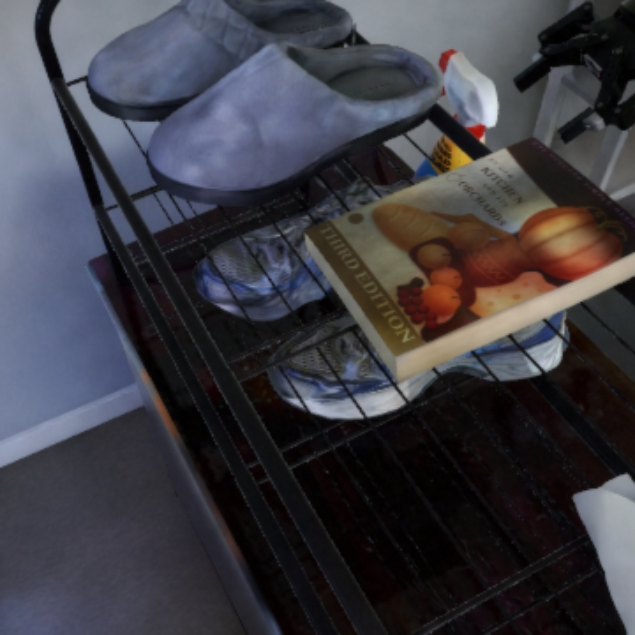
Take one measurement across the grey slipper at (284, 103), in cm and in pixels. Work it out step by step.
Physical size ≈ 10.9 cm
Endpoints: (257, 51), (319, 172)
Size in the image = √((319 - 257)² + (172 - 51)²) = 136 px
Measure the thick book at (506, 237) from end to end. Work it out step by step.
Physical size ≈ 20.6 cm
Endpoints: (347, 308), (604, 194)
Size in the image = √((604 - 347)² + (308 - 194)²) = 281 px
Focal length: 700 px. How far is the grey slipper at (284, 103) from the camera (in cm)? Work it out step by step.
Depth = focal length · physical size / size in the image = 700 · 10.9 / 136 = 56.1 cm
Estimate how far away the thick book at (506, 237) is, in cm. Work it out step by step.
Depth = focal length · physical size / size in the image = 700 · 20.6 / 281 = 51.3 cm
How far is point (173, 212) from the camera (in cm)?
134.2
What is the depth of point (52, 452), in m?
1.695
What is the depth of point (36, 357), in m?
1.477
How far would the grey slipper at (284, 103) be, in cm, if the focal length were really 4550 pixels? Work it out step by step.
Depth = focal length · physical size / size in the image = 4550 · 10.9 / 136 = 364.7 cm
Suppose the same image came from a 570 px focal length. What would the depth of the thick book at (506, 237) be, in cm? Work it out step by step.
Depth = focal length · physical size / size in the image = 570 · 20.6 / 281 = 41.8 cm
